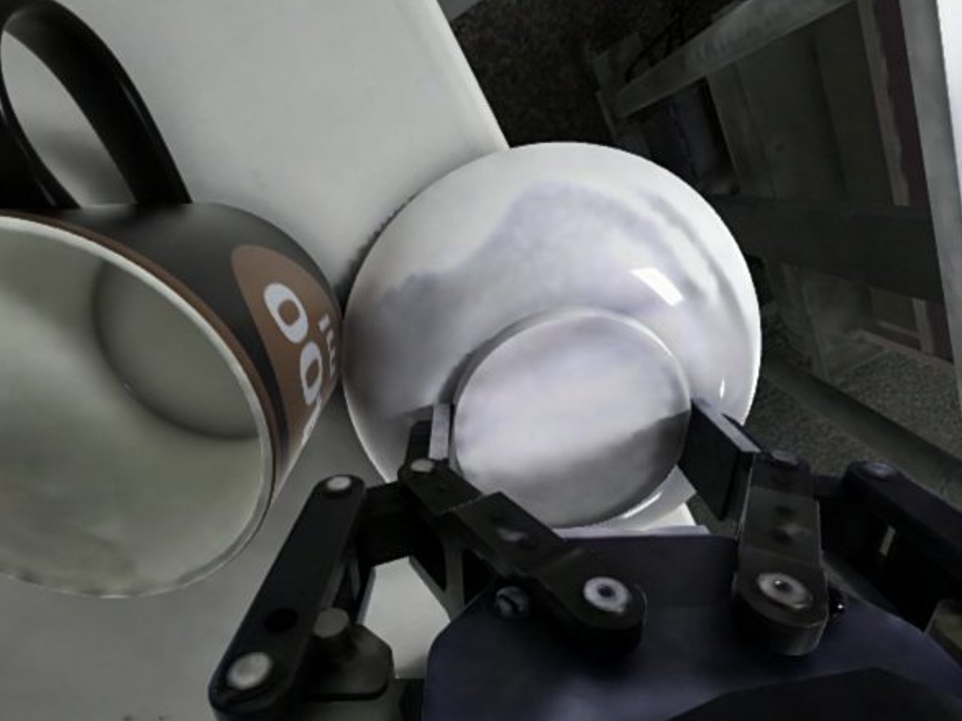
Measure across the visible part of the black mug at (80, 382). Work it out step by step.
Physical size ≈ 12.9 cm
Endpoints: (38, 586), (140, 93)
Apparent size = √((140 - 38)² + (586 - 93)²) = 503 px
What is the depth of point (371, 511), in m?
0.11
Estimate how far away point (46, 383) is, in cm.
15.8
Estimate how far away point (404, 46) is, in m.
0.16
